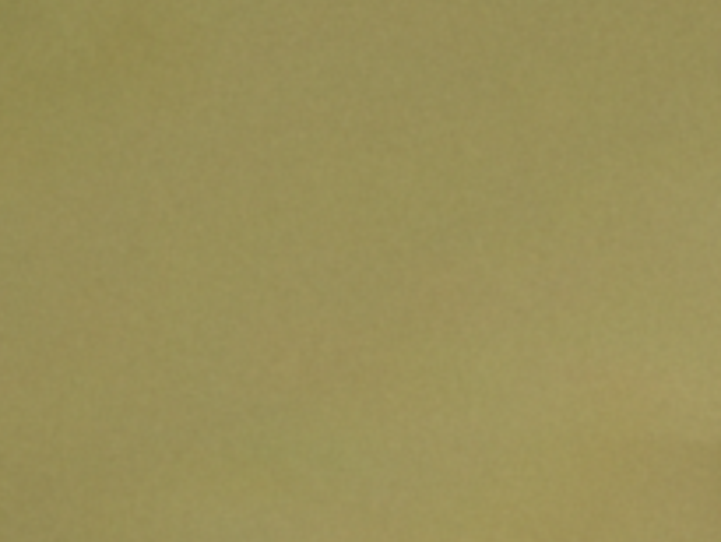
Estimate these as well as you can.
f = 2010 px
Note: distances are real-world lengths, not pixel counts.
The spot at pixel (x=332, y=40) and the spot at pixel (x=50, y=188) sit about 1.7 cm from each other.
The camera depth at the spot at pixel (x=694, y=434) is 9.7 cm.
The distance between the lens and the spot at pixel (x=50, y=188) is 10.6 cm.
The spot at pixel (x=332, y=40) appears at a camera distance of 11.0 cm.
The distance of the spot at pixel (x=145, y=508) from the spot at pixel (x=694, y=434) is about 2.7 cm.
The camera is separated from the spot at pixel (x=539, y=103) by 10.7 cm.
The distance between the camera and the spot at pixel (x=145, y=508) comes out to 9.7 cm.
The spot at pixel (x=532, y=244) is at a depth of 10.2 cm.
